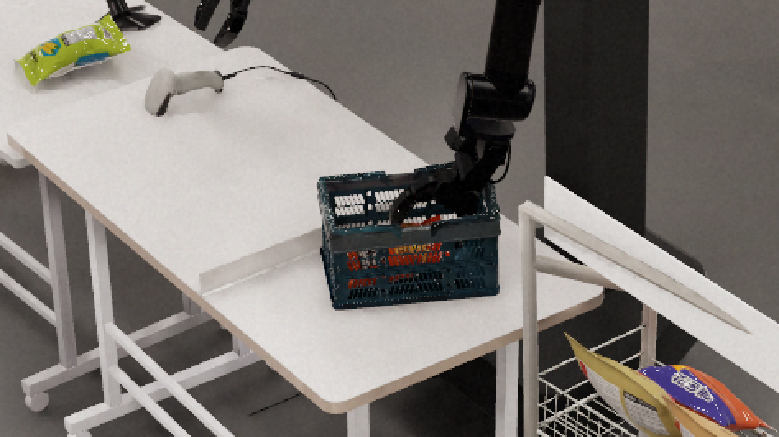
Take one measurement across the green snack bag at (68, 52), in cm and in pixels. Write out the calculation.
True size ≈ 22.7 cm
Edge pixels: (23, 70), (121, 32)
Size in pixels = √((121 - 23)² + (70 - 32)²) = 105 px
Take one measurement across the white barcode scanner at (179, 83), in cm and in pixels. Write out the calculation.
True size ≈ 16.3 cm
Edge pixels: (144, 98), (216, 69)
Size in pixels = √((216 - 144)² + (98 - 69)²) = 78 px
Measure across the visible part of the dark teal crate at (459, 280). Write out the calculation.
True size ≈ 31.1 cm
Edge pixels: (322, 242), (499, 226)
Size in pixels = √((499 - 322)² + (242 - 226)²) = 178 px
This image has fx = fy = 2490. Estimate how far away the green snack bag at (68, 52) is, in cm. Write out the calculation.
Depth = focal length × true size / size in pixels = 2490 × 22.7 / 105 = 538.3 cm
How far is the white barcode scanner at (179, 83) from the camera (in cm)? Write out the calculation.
Depth = focal length × true size / size in pixels = 2490 × 16.3 / 78 = 520.3 cm
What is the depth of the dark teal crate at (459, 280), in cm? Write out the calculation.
Depth = focal length × true size / size in pixels = 2490 × 31.1 / 178 = 435.1 cm
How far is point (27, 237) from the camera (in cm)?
614.8
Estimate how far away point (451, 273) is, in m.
4.402
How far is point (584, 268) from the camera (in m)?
3.704
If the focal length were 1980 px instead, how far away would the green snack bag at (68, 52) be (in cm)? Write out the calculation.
Depth = focal length × true size / size in pixels = 1980 × 22.7 / 105 = 428.1 cm
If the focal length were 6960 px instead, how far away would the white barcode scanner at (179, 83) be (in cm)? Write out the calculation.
Depth = focal length × true size / size in pixels = 6960 × 16.3 / 78 = 1454.5 cm
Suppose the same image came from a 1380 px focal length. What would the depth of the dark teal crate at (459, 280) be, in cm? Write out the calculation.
Depth = focal length × true size / size in pixels = 1380 × 31.1 / 178 = 241.1 cm
